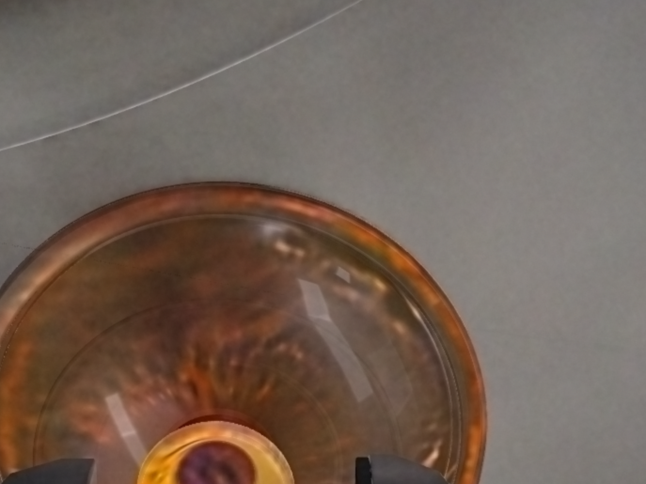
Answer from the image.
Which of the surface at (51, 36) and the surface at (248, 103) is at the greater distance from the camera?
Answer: the surface at (248, 103)
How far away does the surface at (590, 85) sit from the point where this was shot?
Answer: 20.4 cm
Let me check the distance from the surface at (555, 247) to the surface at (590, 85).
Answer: 2.5 cm
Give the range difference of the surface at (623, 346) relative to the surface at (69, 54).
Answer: 9.1 cm
